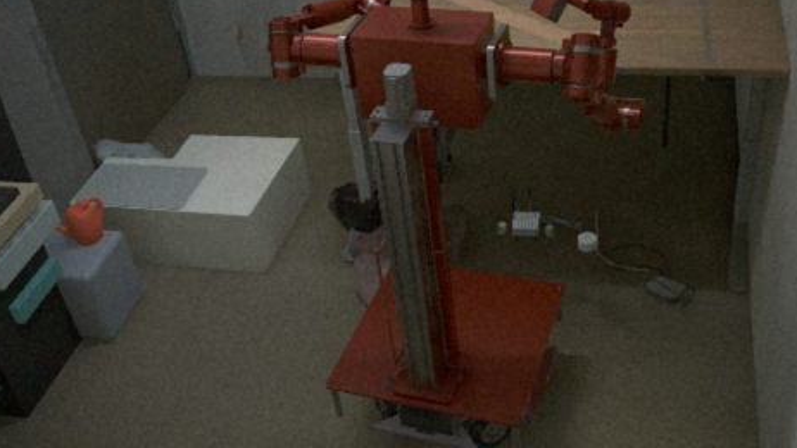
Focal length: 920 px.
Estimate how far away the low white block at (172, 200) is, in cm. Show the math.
Physical span ≈ 86.0 cm
Endpoints: (74, 197), (303, 206)
Span in pixels = √((303 - 74)² + (206 - 197)²) = 229 px
Distance = focal length · physical span / span in pixels = 920 · 86.0 / 229 = 345.5 cm
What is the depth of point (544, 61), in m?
2.086
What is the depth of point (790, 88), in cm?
253.2
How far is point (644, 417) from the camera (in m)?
2.727
